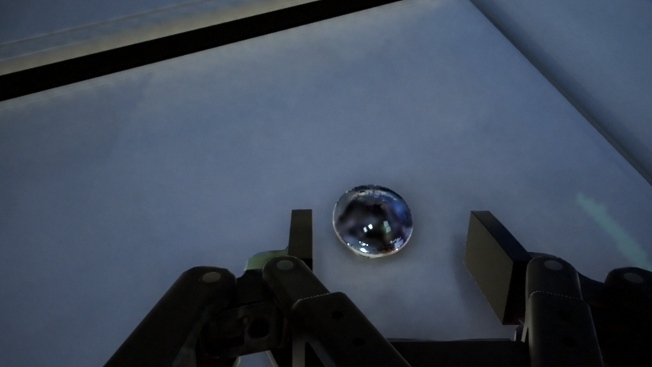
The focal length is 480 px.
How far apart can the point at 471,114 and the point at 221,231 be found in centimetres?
13.8

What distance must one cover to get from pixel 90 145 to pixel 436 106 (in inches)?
6.70

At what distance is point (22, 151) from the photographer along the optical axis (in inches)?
8.66

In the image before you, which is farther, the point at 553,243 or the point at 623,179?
the point at 623,179

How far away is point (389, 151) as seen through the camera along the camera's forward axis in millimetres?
229

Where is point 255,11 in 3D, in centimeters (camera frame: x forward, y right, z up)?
(26.4, -3.9, 9.6)

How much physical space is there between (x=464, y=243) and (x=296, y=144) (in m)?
0.089

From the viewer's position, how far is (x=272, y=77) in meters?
0.253

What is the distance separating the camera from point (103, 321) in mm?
178

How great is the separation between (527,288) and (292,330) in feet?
0.194

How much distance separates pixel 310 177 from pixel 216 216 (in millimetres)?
45

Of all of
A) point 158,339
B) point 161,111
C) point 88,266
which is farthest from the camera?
point 161,111

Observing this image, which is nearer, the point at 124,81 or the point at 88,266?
the point at 88,266

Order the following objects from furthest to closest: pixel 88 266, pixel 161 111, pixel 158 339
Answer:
pixel 161 111 → pixel 88 266 → pixel 158 339

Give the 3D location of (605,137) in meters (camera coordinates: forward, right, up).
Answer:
(0.248, 0.145, 0.024)

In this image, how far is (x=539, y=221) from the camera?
0.690 ft

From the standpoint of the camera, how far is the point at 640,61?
22.4cm

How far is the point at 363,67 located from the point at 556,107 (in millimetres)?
103

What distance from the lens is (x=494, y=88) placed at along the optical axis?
25.5 centimetres

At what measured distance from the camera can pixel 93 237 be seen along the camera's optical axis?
7.76 inches

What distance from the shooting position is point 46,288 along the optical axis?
0.605 ft

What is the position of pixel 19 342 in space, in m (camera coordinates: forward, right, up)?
(0.173, -0.110, -0.057)
